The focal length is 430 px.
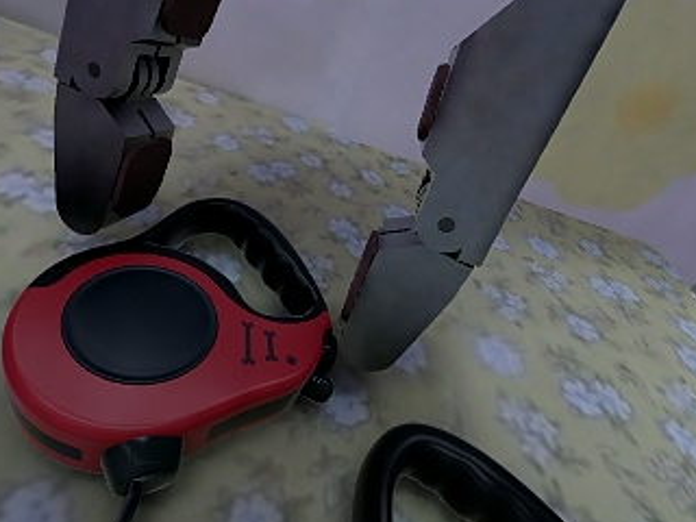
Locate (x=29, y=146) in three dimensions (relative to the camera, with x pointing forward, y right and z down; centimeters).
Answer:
(20.6, -17.4, -6.2)

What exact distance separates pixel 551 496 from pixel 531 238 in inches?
7.58

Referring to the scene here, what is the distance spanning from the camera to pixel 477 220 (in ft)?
0.42

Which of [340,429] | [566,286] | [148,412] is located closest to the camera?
[148,412]

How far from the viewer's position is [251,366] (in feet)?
0.44

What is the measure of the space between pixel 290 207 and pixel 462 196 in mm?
143

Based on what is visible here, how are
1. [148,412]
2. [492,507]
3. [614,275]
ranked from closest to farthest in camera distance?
[148,412]
[492,507]
[614,275]

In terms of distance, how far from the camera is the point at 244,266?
20.2 centimetres

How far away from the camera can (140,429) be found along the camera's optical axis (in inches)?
4.22

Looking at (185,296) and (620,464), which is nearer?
(185,296)

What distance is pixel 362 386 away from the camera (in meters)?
0.18

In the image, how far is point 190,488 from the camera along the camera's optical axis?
5.06 inches

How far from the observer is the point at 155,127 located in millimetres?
150

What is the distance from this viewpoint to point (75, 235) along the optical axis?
17.7 cm

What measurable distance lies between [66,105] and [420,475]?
6.68 inches

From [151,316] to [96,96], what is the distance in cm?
7.4

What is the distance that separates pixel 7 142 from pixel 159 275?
0.482ft

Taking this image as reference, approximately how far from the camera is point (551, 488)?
0.18 metres

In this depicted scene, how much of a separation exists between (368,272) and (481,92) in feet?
0.20

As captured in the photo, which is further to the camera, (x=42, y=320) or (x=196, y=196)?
(x=196, y=196)

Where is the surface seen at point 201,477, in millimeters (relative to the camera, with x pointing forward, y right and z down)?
(132, -48, 67)

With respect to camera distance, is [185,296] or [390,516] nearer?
[390,516]

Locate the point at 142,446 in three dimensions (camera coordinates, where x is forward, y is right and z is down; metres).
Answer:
(0.106, -0.054, 0.048)
